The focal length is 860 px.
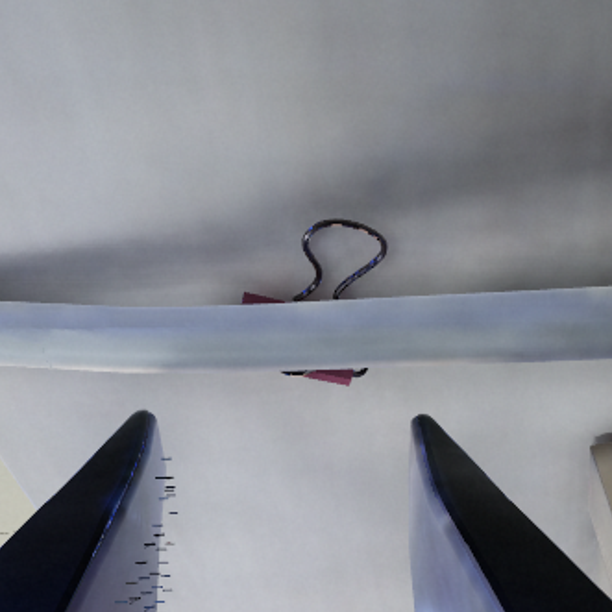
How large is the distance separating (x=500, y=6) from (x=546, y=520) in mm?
88

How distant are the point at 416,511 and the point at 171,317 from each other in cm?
3.5

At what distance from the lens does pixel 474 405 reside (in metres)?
0.122

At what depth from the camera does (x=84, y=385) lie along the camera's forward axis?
0.118 meters

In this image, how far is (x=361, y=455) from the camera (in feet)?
0.423

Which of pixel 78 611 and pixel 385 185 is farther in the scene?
pixel 385 185

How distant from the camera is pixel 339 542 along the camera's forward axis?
5.66 inches

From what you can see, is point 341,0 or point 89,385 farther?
point 89,385

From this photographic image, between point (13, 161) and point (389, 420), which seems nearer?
point (13, 161)

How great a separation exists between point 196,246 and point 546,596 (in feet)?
0.183

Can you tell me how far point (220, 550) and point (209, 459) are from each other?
0.024 meters

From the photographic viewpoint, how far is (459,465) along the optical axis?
0.091 m

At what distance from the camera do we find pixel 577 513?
0.458 feet

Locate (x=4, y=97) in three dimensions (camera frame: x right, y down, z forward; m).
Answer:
(-0.031, -0.022, 0.090)

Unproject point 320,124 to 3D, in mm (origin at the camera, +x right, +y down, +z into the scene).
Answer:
(2, -19, 93)

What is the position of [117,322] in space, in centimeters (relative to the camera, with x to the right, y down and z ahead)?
(-2.1, 0.2, 9.6)

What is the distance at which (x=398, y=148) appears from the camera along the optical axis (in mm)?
95

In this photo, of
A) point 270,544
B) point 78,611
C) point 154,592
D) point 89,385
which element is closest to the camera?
point 78,611

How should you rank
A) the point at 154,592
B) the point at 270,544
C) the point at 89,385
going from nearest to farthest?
the point at 154,592
the point at 89,385
the point at 270,544

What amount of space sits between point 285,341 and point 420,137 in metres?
0.026

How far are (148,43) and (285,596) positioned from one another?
10.5 cm

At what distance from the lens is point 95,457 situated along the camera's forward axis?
0.290ft

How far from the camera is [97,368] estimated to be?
98 millimetres
